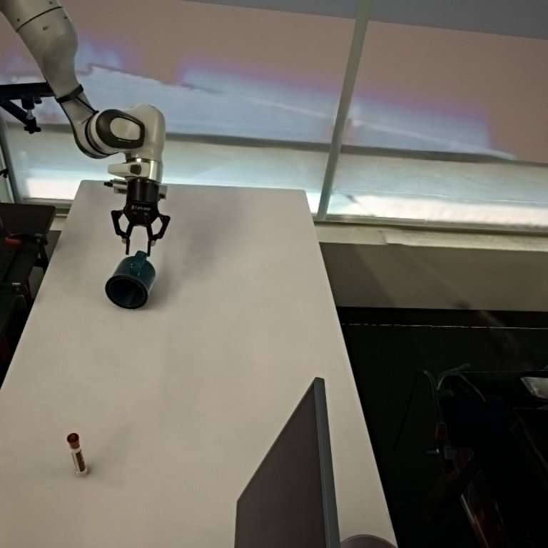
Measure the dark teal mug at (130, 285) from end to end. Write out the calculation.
True size ~ 13.0 cm
Opposite edges: (117, 305), (147, 261)
Size in pixels = sqrt((147 - 117)**2 + (305 - 261)**2) = 53 px
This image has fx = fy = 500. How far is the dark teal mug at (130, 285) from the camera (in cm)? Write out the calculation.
Depth = focal length * true size / size in pixels = 500 * 13.0 / 53 = 122.6 cm
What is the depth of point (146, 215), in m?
1.218
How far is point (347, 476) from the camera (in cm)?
97.7
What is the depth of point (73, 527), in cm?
84.9
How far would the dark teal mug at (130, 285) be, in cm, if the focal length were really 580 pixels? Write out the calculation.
Depth = focal length * true size / size in pixels = 580 * 13.0 / 53 = 142.3 cm
